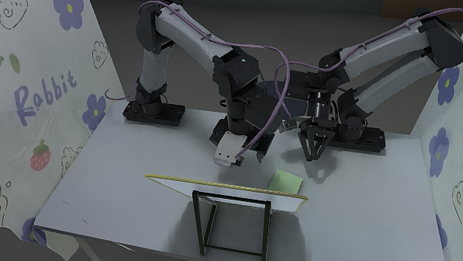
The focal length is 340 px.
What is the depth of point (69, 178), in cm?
100.1
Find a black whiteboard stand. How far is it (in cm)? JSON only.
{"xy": [199, 227], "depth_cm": 74.7}
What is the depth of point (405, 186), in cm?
93.2
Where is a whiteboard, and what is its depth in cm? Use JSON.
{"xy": [179, 183], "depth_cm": 62.7}
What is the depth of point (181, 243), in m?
0.847
